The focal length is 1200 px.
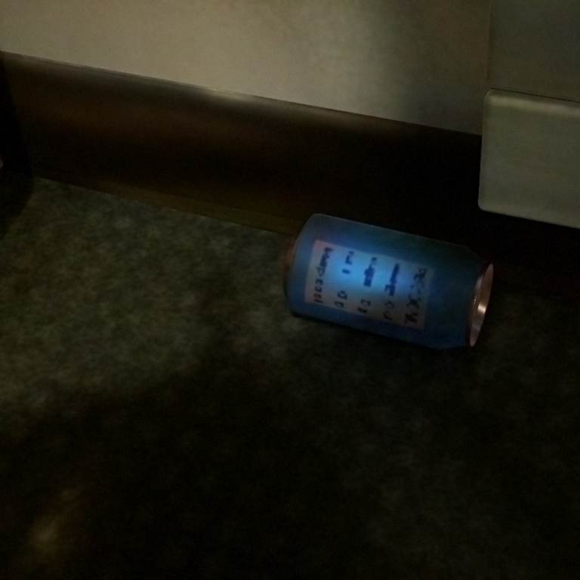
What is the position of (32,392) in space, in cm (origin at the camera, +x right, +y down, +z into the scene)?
(-16.2, 6.4, 75.5)

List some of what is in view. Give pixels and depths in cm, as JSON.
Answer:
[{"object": "blue can", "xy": [351, 293], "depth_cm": 73.4}]

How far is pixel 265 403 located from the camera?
73.9 centimetres

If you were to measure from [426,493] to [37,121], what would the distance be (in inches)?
15.48

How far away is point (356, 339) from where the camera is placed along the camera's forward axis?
0.772m

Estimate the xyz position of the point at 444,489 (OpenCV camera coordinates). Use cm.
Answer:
(8.8, 11.4, 68.8)

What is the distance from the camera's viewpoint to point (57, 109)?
2.783ft

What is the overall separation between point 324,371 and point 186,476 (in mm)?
112

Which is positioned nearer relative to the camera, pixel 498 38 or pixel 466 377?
pixel 498 38

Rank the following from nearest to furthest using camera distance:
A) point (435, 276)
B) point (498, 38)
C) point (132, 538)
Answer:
1. point (498, 38)
2. point (132, 538)
3. point (435, 276)

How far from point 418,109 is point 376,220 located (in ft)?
0.321

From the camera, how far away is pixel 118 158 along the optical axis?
0.860 metres

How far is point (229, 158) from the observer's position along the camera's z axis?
82.0cm

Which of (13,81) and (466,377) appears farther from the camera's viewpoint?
(13,81)

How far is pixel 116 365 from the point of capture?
767 mm

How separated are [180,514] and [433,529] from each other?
5.63 inches

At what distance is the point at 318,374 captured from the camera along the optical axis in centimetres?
75.3

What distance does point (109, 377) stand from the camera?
76.0 centimetres
